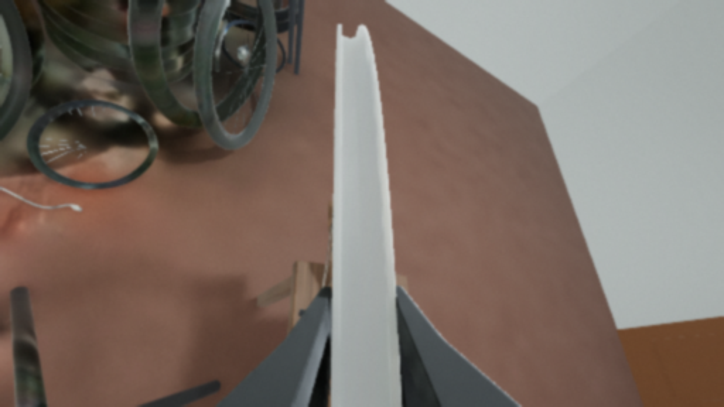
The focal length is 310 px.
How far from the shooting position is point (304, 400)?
61mm

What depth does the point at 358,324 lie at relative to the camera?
0.099 m

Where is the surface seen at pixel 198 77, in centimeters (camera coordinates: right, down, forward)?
(-42.0, -32.5, 79.6)

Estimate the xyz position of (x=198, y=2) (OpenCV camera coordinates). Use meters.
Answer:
(-0.529, -0.652, 1.002)

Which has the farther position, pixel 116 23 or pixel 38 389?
pixel 116 23

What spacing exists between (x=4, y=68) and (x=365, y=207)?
1.184 metres

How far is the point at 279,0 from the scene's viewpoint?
167.5cm

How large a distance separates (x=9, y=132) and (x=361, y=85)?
117.0cm

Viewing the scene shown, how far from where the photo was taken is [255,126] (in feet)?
4.041

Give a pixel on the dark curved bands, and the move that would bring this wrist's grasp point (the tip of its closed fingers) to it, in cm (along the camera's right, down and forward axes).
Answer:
(122, 34), offset (-71.3, -53.6, 81.3)

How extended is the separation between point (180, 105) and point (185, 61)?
32.7 centimetres

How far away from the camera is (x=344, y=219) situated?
111 millimetres

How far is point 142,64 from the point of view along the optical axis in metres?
0.768

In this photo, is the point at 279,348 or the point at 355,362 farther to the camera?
the point at 355,362

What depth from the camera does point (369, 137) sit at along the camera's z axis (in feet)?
0.431

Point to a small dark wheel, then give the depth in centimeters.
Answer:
(61, 109), 92.5 centimeters

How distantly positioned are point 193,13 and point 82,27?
304 millimetres

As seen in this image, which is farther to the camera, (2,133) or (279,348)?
(2,133)

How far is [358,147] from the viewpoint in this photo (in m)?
0.130

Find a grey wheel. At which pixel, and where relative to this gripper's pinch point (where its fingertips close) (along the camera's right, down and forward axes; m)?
[215, 14], offset (-0.366, -0.505, 0.666)
